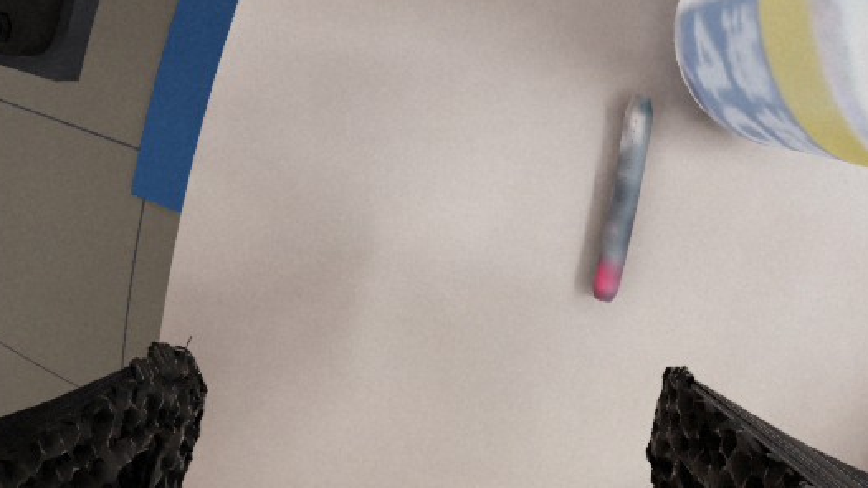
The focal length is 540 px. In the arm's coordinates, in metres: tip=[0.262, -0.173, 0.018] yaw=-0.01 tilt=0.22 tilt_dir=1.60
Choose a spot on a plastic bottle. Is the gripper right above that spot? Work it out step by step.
Plastic bottle: at (763, 65)
Spot straight below the gripper: (435, 278)
Error right in the picture ≈ 0.064 m
Error up in the picture ≈ 0.066 m
Picture right, in the arm's axes = (cos(yaw), sin(yaw)) = (cos(-0.01), sin(-0.01)) = (1.000, -0.010)
Picture up, in the arm's axes = (-sin(yaw), cos(yaw)) = (0.010, 1.000)
Move = error right * picture right + error up * picture up = 0.064 * (1.000, -0.010) + 0.066 * (0.010, 1.000) = (0.065, 0.065) m
Target = tip + move = (0.262, -0.173) + (0.065, 0.065) = (0.327, -0.108) m
Distance to move = sqrt(0.065^2 + 0.065^2) = 0.092 m
Lined up (within 0.02 m)? 0.092 >= 0.02, so no
